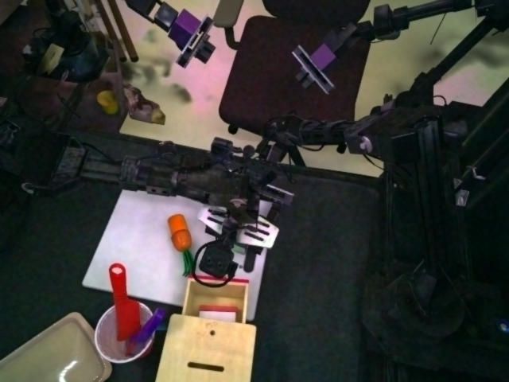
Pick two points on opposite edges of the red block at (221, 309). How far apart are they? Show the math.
True span ≈ 7.5 cm
Opposite edges: (199, 308), (237, 310)
Apparent span = sqrt((237 - 199)^2 + (310 - 308)^2) = 38 px
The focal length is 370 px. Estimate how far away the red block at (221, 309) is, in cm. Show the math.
Depth = focal length * true span / apparent span = 370 * 7.5 / 38 = 73.0 cm
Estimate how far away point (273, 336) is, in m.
0.741
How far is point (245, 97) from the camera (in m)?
1.299
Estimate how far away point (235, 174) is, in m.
0.583
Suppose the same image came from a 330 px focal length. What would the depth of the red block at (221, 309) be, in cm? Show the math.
Depth = focal length * true span / apparent span = 330 * 7.5 / 38 = 65.1 cm
